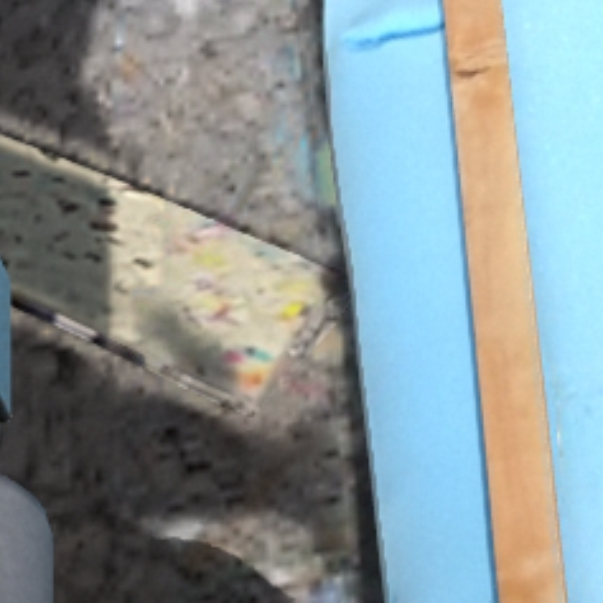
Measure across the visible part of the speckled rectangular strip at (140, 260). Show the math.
Real size ≈ 12.2 cm
Opposite edges: (105, 348), (165, 201)
Apparent size = √((165 - 105)² + (348 - 201)²) = 159 px
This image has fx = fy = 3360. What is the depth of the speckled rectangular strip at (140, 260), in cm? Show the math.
Distance from the camera = focal length × real size / apparent size = 3360 × 12.2 / 159 = 257.8 cm
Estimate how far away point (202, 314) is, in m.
2.42
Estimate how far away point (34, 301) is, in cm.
244.0
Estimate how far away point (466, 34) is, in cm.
165.4
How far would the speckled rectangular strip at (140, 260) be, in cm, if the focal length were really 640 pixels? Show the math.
Distance from the camera = focal length × real size / apparent size = 640 × 12.2 / 159 = 49.1 cm
